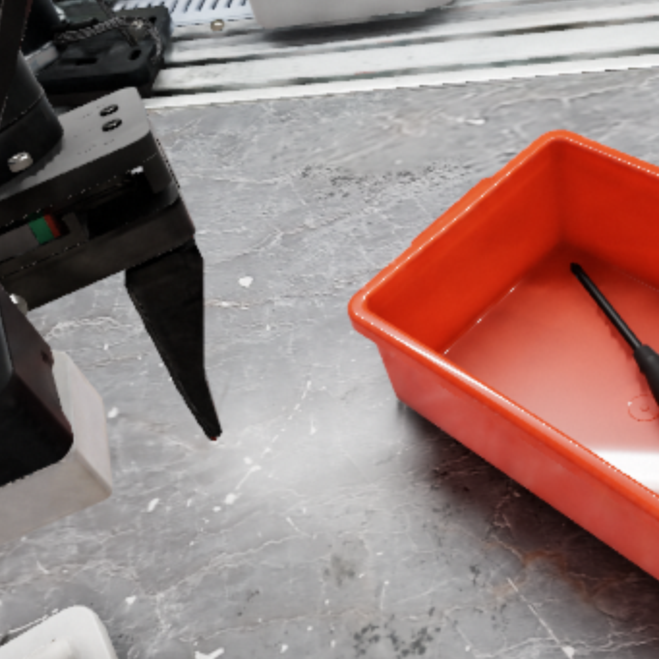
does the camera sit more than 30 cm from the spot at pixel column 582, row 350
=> yes
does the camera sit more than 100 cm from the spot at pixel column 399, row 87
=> no
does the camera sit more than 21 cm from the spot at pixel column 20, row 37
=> no
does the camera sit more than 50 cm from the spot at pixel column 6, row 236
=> no
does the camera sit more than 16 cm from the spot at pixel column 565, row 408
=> yes
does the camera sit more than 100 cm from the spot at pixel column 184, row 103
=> no
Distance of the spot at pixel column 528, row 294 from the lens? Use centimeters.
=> Close to 43 cm.
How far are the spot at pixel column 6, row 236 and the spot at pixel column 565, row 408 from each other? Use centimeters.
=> It comes to 24 cm.
